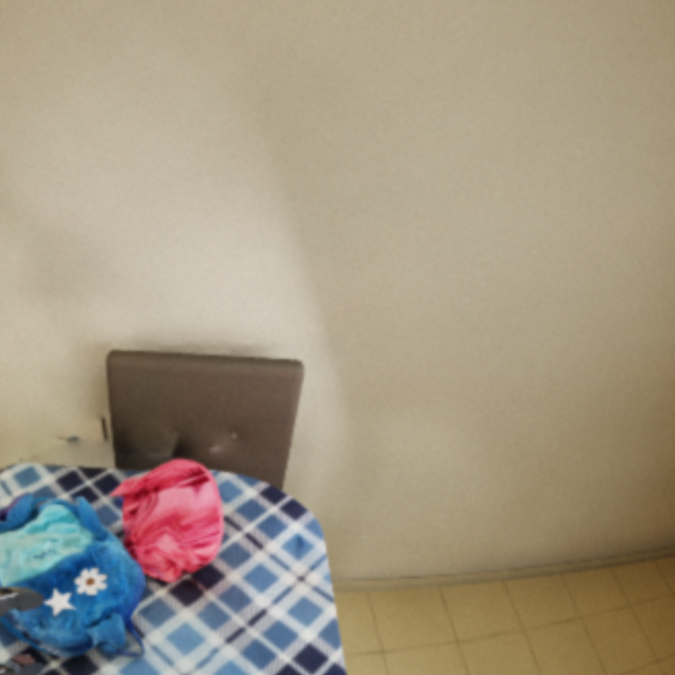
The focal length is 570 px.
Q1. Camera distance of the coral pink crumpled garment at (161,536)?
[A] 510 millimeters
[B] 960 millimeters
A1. [B] 960 millimeters

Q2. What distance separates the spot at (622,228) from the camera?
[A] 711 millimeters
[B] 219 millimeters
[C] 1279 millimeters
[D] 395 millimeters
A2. [C] 1279 millimeters

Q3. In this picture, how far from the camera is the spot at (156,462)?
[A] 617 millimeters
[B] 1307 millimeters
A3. [B] 1307 millimeters

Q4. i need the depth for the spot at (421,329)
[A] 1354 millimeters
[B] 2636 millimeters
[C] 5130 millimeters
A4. [A] 1354 millimeters

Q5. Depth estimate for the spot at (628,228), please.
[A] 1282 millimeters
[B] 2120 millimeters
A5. [A] 1282 millimeters

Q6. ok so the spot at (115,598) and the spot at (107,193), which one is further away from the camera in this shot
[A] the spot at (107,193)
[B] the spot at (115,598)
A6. [A] the spot at (107,193)

